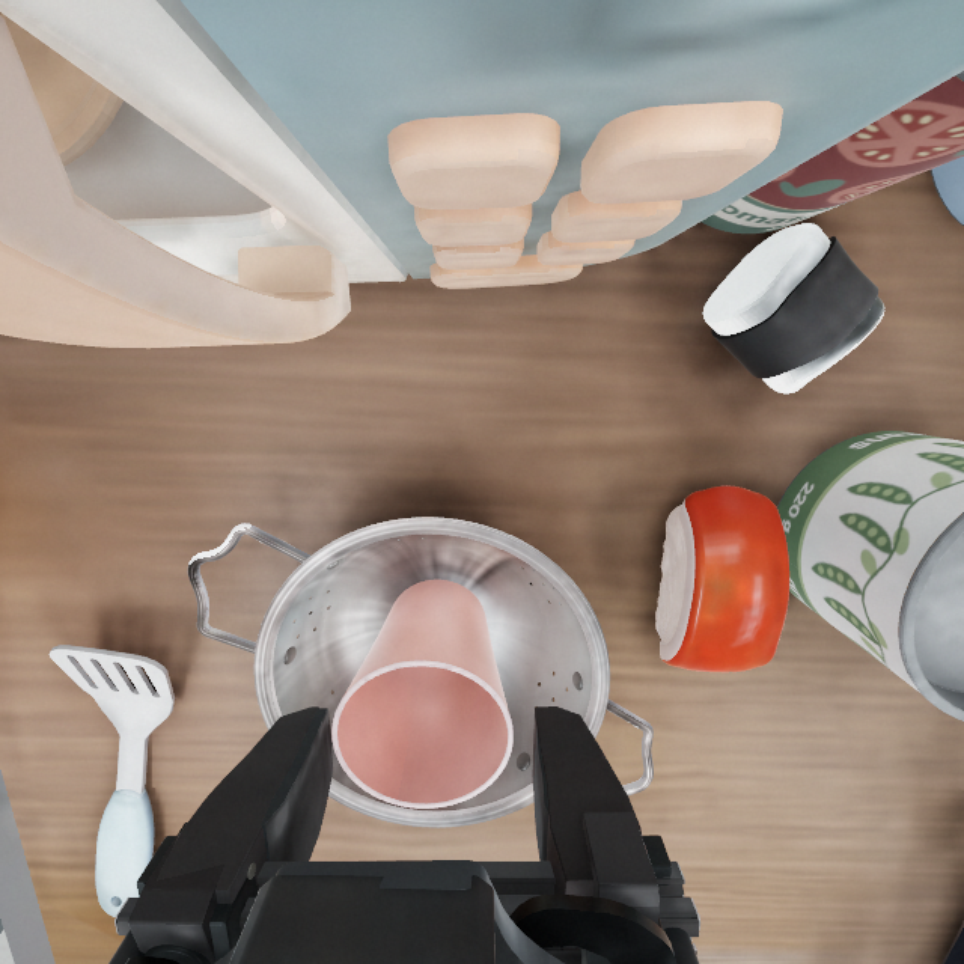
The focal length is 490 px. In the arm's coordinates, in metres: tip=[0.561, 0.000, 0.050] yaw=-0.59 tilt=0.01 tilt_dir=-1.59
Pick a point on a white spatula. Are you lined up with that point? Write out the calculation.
White spatula: pixel (121, 812)
Going straight down, the gripper lands at: (442, 653)
Error right in the picture: about -0.120 m
Error up in the picture: about -0.066 m
Picture right, in the arm's axes = (cos(yaw), sin(yaw)) = (cos(-0.59), sin(-0.59)) = (0.831, -0.556)
Picture up, in the arm's axes = (-sin(yaw), cos(yaw)) = (0.556, 0.831)
Move = error right * picture right + error up * picture up = -0.120 * (0.831, -0.556) + (-0.066) * (0.556, 0.831) = (-0.136, 0.012) m
Target = tip + move = (0.561, 0.000) + (-0.136, 0.012) = (0.425, 0.012) m
Length of the move = sqrt((-0.136)^2 + 0.012^2) = 0.137 m
Lined up (within 0.02 m)? 0.137 >= 0.02, so no
